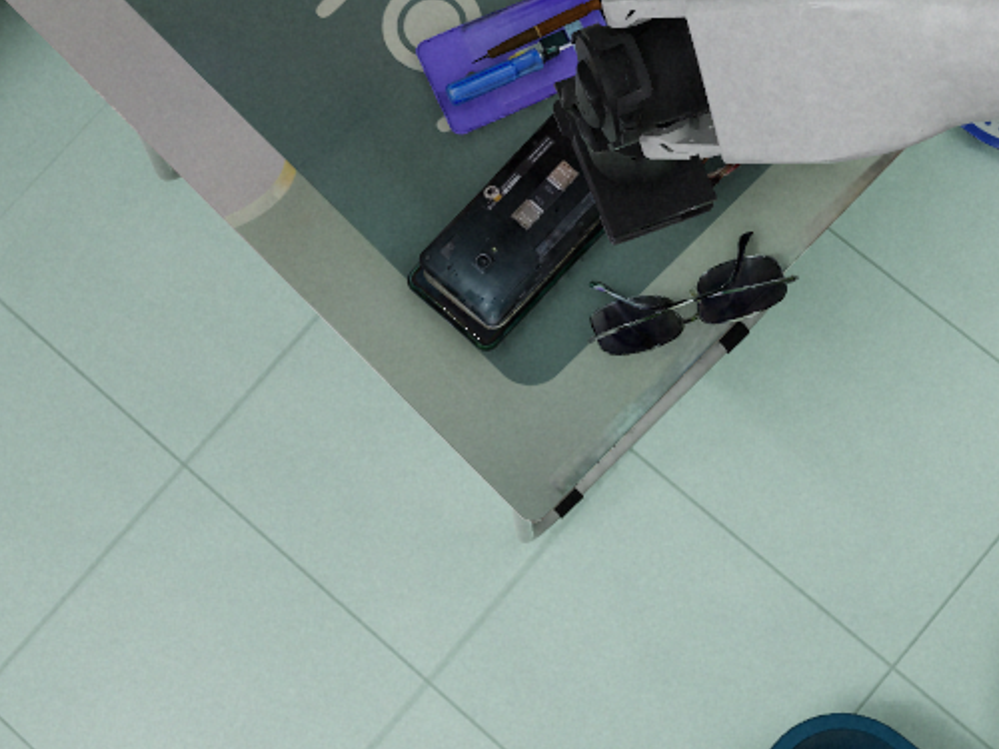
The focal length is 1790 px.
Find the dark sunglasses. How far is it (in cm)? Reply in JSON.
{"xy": [746, 288], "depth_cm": 117.9}
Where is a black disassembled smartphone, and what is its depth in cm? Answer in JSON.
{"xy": [538, 184], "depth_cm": 118.7}
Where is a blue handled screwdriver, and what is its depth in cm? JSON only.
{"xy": [482, 80], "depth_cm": 122.7}
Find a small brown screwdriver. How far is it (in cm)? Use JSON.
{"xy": [554, 26], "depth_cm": 124.0}
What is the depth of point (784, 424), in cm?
173.3
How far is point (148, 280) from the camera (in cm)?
180.7
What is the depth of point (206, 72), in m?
1.260
